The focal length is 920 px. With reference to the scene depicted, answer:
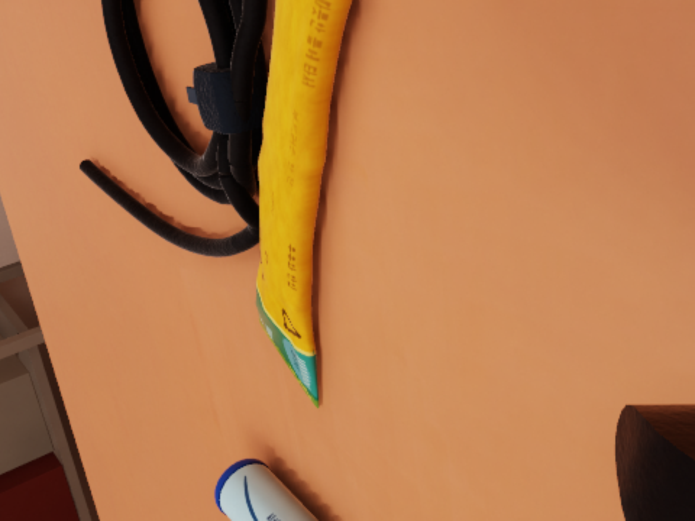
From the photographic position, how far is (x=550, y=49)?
0.123 m

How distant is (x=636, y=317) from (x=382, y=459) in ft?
0.319

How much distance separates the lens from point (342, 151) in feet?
0.585

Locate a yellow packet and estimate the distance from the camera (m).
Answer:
(304, 22), 0.156 m

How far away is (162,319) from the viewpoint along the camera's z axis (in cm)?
32.1

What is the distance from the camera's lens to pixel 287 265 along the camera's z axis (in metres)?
0.200

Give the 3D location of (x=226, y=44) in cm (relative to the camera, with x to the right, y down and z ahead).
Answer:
(-2.5, -4.4, 18.8)

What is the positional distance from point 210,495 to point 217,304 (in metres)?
0.111

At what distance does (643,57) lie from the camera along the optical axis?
0.364 ft

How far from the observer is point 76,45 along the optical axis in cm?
29.7

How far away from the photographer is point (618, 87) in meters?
0.116

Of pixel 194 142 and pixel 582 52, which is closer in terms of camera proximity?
pixel 582 52

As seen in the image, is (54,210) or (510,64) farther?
(54,210)

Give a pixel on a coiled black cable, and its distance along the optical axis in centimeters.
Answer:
(236, 39), 18.4 centimeters

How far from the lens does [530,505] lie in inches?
6.53

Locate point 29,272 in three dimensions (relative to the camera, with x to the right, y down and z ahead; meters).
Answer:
(-0.174, 0.007, 0.506)

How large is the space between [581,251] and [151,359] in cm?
24.9

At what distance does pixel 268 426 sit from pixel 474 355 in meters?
0.117

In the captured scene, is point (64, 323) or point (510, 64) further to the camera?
point (64, 323)
